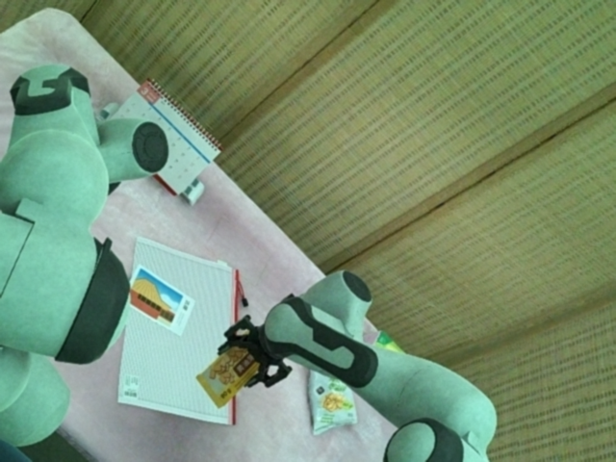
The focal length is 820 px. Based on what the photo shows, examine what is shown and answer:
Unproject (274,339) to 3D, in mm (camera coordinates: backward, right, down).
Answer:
(-1305, -53, 173)

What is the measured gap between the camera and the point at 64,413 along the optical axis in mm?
1019

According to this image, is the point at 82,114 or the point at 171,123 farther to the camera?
the point at 171,123

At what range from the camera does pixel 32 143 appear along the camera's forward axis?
76.7 centimetres

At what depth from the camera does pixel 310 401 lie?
1.749 metres

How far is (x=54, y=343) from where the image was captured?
0.712 m

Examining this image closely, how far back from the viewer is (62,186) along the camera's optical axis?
749 mm

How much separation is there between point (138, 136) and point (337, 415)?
2.916ft

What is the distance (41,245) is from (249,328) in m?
0.841

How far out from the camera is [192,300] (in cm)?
166.8

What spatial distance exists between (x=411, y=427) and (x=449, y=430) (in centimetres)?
4.7

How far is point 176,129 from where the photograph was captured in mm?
1662

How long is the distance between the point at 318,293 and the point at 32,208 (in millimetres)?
729

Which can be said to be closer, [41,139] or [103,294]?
[103,294]

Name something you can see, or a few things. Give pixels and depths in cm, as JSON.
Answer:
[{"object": "white zipper pouch", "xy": [163, 366], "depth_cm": 156.6}, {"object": "postcard", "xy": [147, 295], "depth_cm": 160.8}]

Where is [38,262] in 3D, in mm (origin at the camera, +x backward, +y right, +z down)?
(-699, -231, 27)

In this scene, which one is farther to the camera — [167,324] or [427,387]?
[167,324]

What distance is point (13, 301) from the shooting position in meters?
0.688
